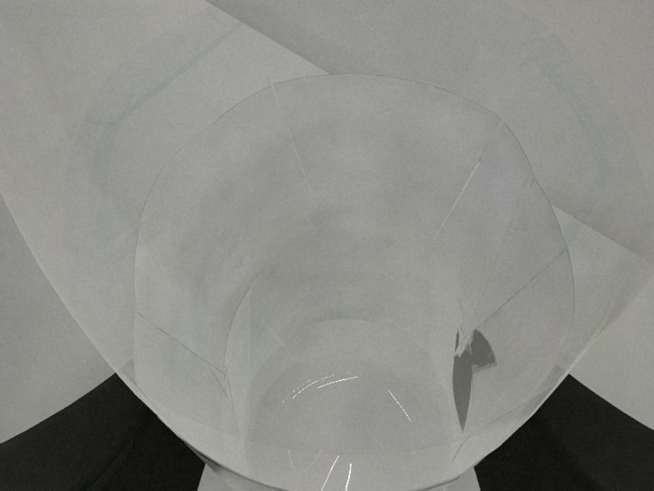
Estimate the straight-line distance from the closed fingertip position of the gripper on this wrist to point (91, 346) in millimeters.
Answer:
111

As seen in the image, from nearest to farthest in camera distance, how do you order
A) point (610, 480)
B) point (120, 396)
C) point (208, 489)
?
point (610, 480) → point (120, 396) → point (208, 489)

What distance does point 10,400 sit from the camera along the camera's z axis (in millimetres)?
175

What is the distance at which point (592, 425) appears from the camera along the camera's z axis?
0.072 metres

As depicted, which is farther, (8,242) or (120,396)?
(8,242)

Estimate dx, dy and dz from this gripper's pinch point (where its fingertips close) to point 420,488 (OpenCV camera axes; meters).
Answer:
(0.005, 0.004, -0.065)

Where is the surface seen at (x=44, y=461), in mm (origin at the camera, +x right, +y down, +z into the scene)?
(-33, 25, 65)

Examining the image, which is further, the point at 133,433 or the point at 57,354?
the point at 57,354

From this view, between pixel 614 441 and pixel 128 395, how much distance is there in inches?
2.62

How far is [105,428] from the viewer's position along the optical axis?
0.239ft

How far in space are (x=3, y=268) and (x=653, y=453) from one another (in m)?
0.199

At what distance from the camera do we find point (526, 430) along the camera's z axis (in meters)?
0.077

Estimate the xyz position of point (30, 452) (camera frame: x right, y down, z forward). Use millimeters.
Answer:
(-36, 25, 67)

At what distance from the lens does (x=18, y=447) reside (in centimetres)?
6.8

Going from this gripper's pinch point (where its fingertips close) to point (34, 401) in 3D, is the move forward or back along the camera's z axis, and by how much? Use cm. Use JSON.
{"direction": "forward", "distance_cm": 5.7}

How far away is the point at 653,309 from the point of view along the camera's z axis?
0.269 metres

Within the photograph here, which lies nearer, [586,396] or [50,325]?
[586,396]

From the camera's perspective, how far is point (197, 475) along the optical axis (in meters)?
0.103

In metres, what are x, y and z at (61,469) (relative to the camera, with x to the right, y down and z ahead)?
(-0.030, 0.026, 0.063)

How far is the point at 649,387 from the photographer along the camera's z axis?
248 millimetres

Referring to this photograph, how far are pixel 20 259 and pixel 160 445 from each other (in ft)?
0.470

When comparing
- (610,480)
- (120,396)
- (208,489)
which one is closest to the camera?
(610,480)

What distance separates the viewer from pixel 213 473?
183 mm

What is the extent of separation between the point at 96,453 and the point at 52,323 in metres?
0.139

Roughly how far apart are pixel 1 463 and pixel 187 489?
0.131 ft

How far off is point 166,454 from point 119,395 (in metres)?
0.012

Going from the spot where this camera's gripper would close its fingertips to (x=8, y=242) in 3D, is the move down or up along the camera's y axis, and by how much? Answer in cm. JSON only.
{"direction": "up", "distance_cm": 2.1}
